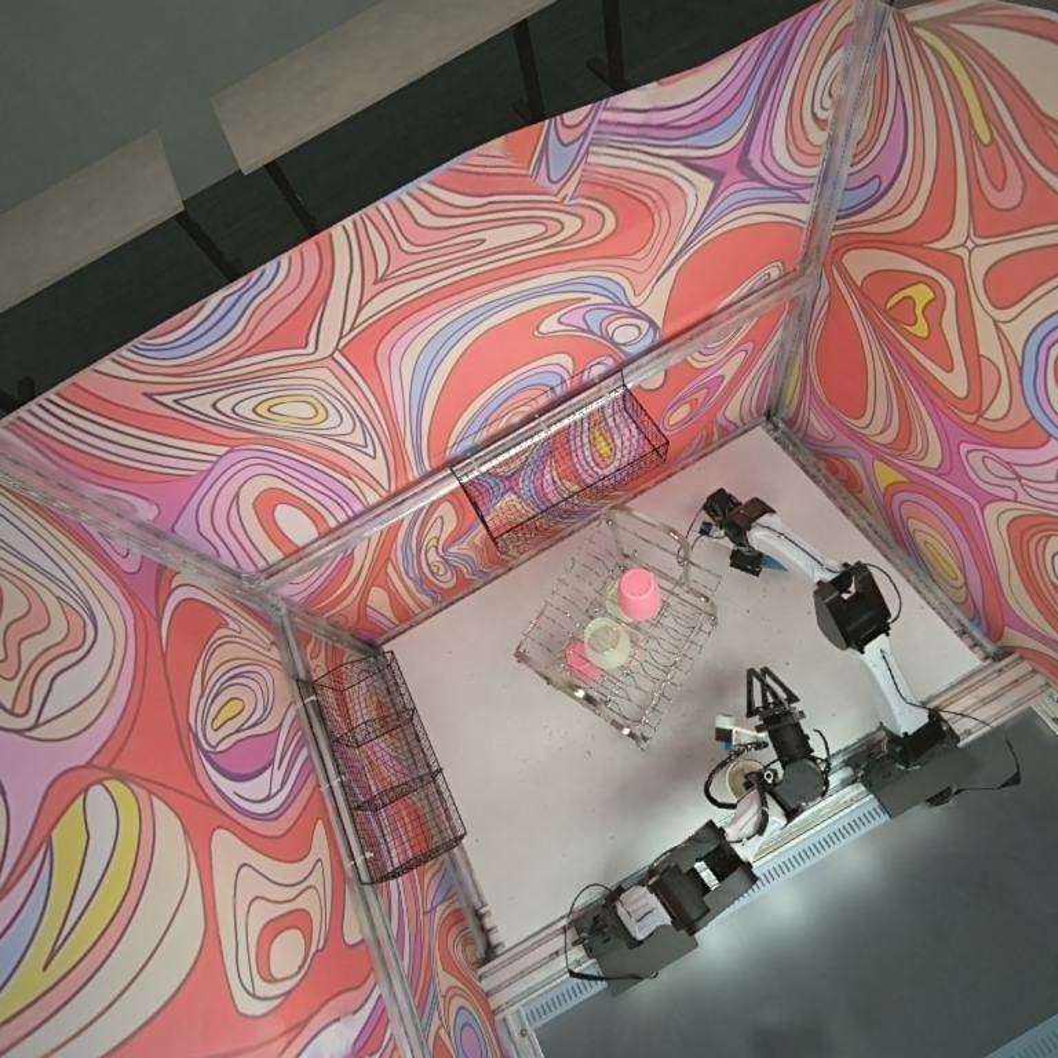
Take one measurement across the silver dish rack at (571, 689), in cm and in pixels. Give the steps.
Physical size ≈ 32.8 cm
Edge pixels: (577, 702), (684, 537)
Size in the image = √((684 - 577)² + (702 - 537)²) = 197 px
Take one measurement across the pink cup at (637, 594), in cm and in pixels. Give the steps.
Physical size ≈ 7.6 cm
Edge pixels: (617, 594), (660, 594)
Size in the image = 660 - 617 = 43 px
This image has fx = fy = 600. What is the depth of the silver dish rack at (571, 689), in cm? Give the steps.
Depth = focal length × physical size / size in the image = 600 × 32.8 / 197 = 99.9 cm
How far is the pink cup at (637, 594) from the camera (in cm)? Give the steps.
Depth = focal length × physical size / size in the image = 600 × 7.6 / 43 = 106.0 cm
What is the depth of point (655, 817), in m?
1.210
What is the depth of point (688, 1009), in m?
1.079
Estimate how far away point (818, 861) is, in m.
1.125
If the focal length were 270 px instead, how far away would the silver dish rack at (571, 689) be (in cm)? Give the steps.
Depth = focal length × physical size / size in the image = 270 × 32.8 / 197 = 45.0 cm
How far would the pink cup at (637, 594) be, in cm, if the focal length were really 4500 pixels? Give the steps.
Depth = focal length × physical size / size in the image = 4500 × 7.6 / 43 = 795.3 cm
